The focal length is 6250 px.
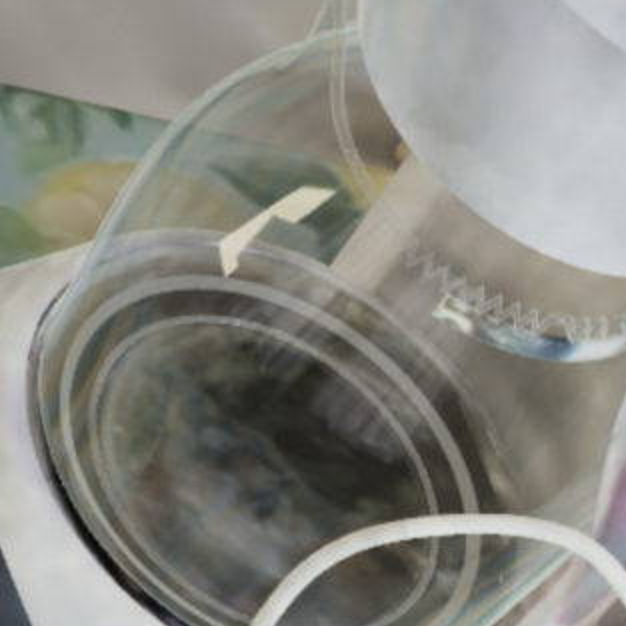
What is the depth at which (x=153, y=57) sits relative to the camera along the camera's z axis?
9.568 feet

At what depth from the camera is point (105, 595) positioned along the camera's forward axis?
5.108ft

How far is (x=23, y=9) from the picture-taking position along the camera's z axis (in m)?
2.895

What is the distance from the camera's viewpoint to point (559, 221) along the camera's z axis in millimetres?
1448

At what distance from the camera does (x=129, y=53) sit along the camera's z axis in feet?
9.548

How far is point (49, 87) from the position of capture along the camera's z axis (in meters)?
2.871
